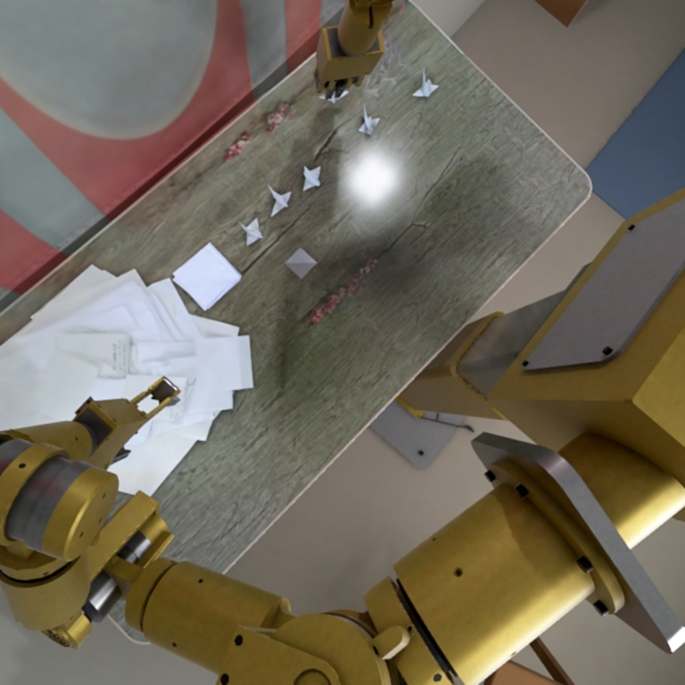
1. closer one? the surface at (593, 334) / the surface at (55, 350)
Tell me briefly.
The surface at (593, 334), I think.
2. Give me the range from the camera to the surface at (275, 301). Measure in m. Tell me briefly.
0.840 m or so.
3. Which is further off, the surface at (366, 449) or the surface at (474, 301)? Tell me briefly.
Farther: the surface at (366, 449)
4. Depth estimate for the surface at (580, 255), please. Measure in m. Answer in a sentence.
The depth is 1.701 m.
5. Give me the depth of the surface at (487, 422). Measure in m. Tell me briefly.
1.597 m or so.
